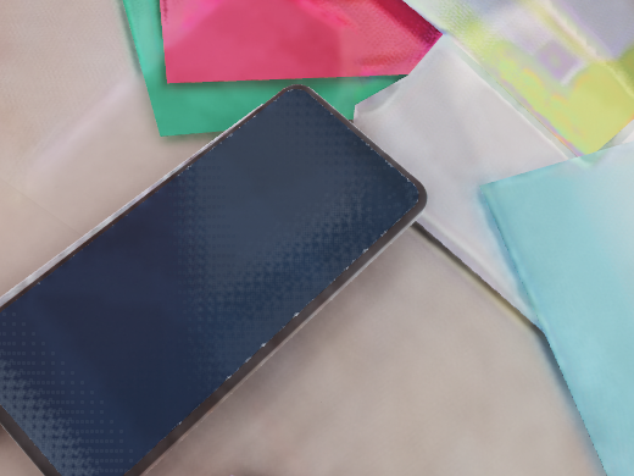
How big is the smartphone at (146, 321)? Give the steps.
Actual span ≈ 16.8 cm
Edges: (14, 441), (359, 130)
Span in the image = sqrt((359 - 14)^2 + (441 - 130)^2) = 464 px
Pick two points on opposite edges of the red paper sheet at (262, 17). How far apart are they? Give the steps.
Actual span ≈ 12.6 cm
Edges: (162, 21), (417, 12)
Span in the image = sqrt((417 - 162)^2 + (21 - 12)^2) = 255 px
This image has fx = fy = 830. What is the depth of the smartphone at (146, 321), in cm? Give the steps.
Depth = focal length * actual span / span in the image = 830 * 16.8 / 464 = 30.1 cm
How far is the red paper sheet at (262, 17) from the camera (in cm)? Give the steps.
Depth = focal length * actual span / span in the image = 830 * 12.6 / 255 = 41.0 cm
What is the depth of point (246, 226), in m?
0.312
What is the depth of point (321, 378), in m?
0.329
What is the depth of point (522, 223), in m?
0.363
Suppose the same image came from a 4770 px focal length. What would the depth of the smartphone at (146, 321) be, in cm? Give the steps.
Depth = focal length * actual span / span in the image = 4770 * 16.8 / 464 = 172.7 cm
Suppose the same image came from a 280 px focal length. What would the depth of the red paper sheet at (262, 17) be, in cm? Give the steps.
Depth = focal length * actual span / span in the image = 280 * 12.6 / 255 = 13.8 cm
